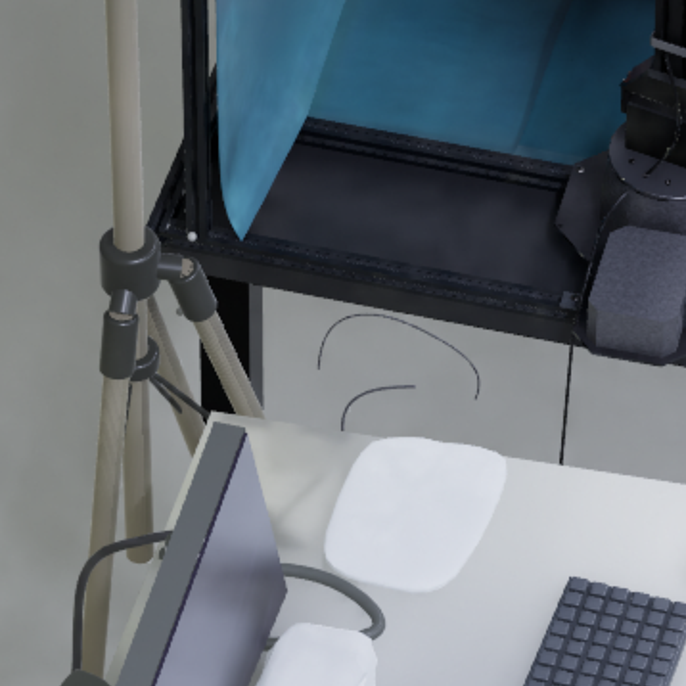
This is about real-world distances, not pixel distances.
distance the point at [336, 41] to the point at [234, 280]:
1 ft
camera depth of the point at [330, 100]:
16 ft
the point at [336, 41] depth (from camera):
16 ft
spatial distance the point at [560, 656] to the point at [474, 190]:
2 ft
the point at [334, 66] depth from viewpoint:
16 ft
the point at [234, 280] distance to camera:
15 ft
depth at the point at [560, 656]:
14 ft
